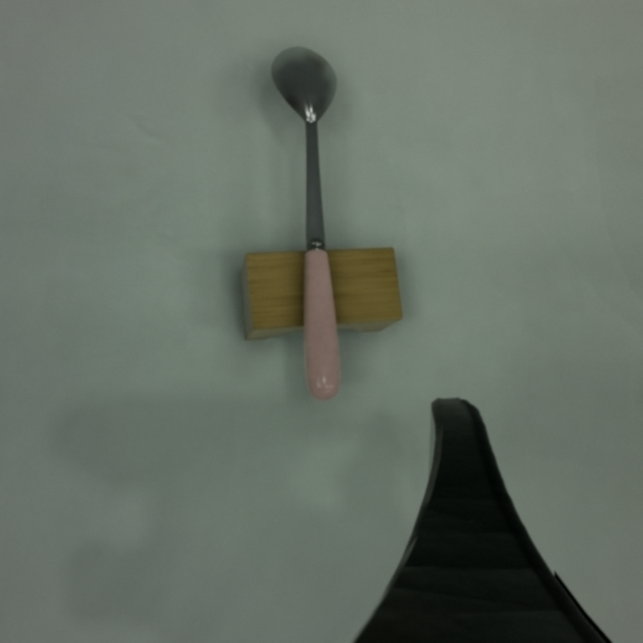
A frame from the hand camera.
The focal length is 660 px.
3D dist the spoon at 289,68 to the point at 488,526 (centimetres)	22.4
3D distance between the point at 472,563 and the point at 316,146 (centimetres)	20.9
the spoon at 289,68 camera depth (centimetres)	25.8
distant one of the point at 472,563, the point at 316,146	point at 316,146
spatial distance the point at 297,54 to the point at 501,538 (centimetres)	23.4
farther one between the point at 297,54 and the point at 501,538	point at 297,54
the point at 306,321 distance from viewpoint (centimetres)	23.9
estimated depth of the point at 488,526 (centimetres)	7.3
